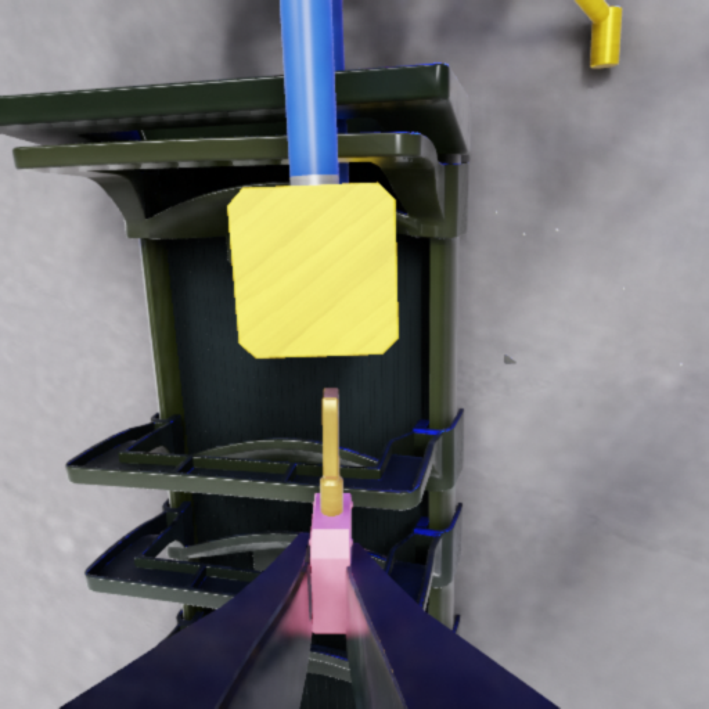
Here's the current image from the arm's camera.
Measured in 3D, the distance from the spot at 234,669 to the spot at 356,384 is 149 millimetres.
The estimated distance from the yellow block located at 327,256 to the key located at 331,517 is 60 millimetres.
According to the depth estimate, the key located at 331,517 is 129 millimetres from the camera.
